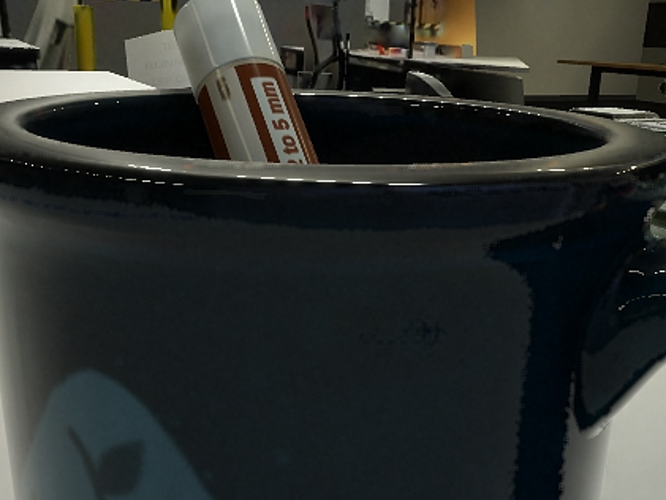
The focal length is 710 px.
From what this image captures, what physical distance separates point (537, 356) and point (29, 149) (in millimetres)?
56

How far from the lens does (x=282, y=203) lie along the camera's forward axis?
2.38 inches

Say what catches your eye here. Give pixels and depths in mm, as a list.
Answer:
- brown-and-white marker [260,106]: 124 mm

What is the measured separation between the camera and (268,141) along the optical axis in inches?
4.78

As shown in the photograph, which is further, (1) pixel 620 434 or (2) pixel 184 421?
(1) pixel 620 434

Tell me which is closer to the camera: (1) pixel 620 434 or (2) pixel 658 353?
(2) pixel 658 353

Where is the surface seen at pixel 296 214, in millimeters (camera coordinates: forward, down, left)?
(61, -3, 3)

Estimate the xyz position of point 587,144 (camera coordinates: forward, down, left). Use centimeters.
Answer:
(11.0, -1.7, -4.1)

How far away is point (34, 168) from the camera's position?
6.7 cm

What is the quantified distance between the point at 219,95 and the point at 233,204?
70mm

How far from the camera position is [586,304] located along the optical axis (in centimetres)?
7.8

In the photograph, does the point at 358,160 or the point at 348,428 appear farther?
the point at 358,160

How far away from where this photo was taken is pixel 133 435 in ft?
0.245

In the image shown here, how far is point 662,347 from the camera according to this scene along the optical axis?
0.078m

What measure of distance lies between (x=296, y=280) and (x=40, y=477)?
0.149 ft

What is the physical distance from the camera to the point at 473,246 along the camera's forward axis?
6.5cm

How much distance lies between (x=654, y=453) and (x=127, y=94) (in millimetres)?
160

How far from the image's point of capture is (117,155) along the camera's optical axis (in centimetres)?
6.8
